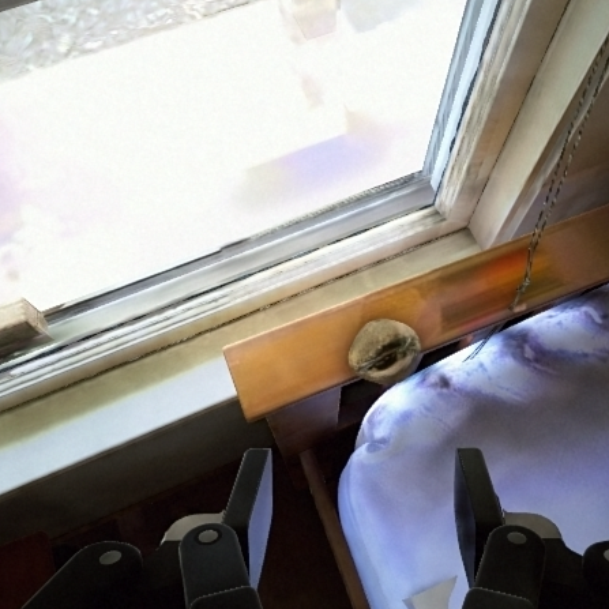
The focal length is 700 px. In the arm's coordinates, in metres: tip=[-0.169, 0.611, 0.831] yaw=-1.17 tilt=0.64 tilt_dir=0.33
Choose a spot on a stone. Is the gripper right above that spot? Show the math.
Stone: at (379, 346)
Spot straight below the gripper: (331, 536)
Offset right in the image ≈ 0.031 m
Offset up in the image ≈ 0.131 m
Image right, in the arm's axes = (cos(yaw), sin(yaw)) = (cos(-1.17), sin(-1.17)) = (0.390, -0.921)
Image up, in the arm's axes = (-sin(yaw), cos(yaw)) = (0.921, 0.390)
Move = offset right × image right + offset up × image up = 0.031 × (0.390, -0.921) + 0.131 × (0.921, 0.390) = (0.133, 0.023) m
New position = tip + move = (-0.169, 0.611) + (0.133, 0.023) = (-0.036, 0.634) m
Length of the move = √(0.133² + 0.023²) = 0.135 m
Lined up (within 0.02 m)? 0.135 ≥ 0.02, so no
